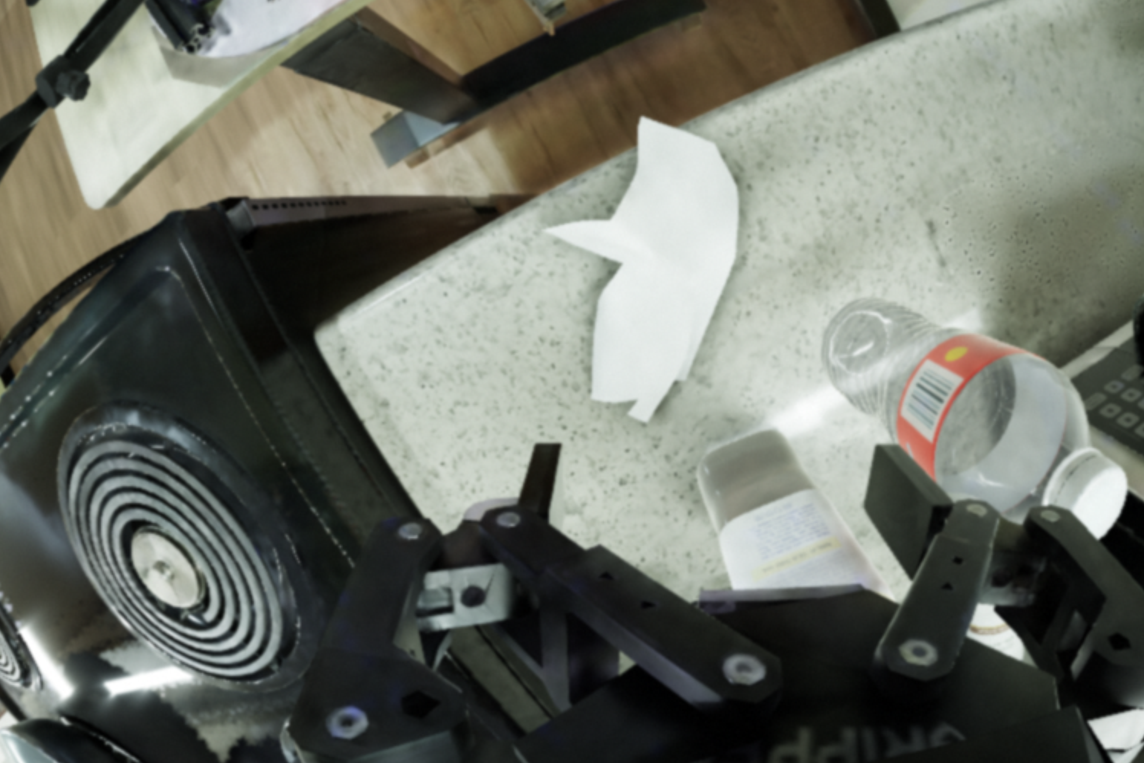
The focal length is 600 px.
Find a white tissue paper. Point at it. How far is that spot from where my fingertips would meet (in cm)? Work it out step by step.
Where the fingertips would meet: pixel (715, 457), depth ≈ 16.8 cm
White tissue paper: pixel (690, 239), depth ≈ 29.7 cm
Ahead = object depth − fingertip depth = 29.7 − 16.8 = 12.9 cm
Right of the fingertips ≈ 1.6 cm
Down from the fingertips ≈ -8.8 cm
Distance = √(ahead² + right² + down²) = √(12.9² + 1.6² + (-8.8)²) = 15.7 cm
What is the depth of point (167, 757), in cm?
39.3
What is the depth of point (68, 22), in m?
0.310
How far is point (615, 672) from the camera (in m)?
0.100
